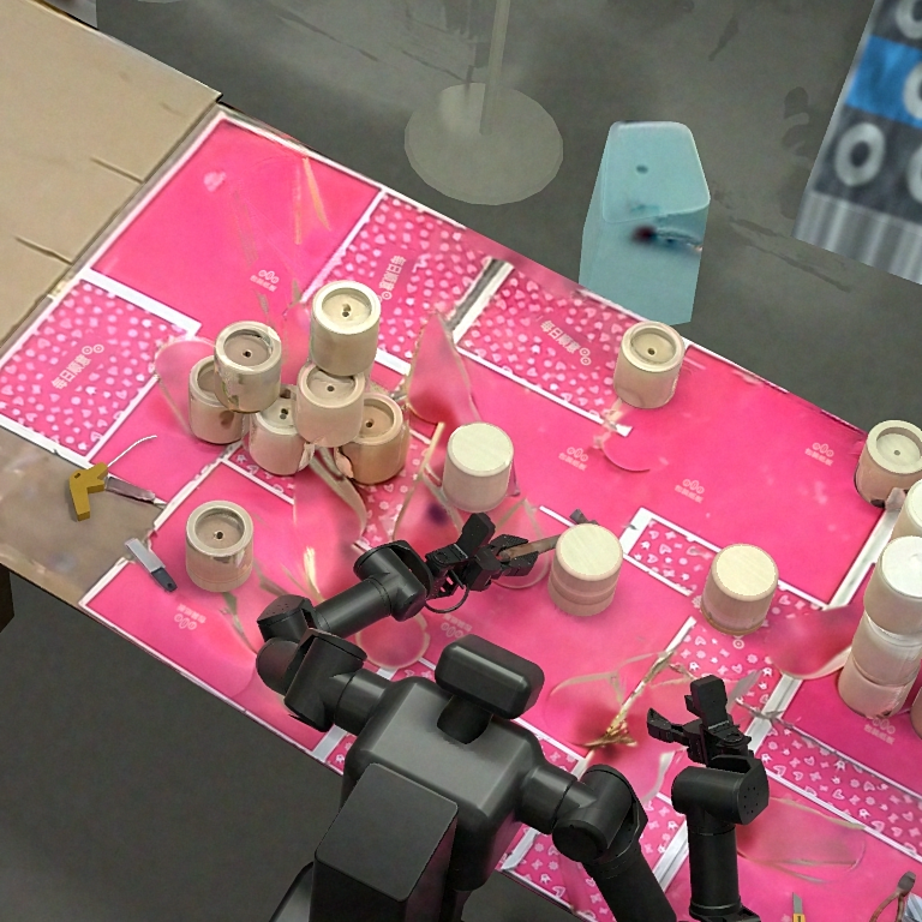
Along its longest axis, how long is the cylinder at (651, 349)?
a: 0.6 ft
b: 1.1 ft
a
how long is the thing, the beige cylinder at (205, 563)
0.6 ft
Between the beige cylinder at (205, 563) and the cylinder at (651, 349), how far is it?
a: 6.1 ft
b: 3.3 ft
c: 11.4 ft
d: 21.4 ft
b
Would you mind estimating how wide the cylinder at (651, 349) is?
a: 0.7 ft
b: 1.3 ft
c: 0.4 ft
c
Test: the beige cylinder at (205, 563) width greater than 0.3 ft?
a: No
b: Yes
b
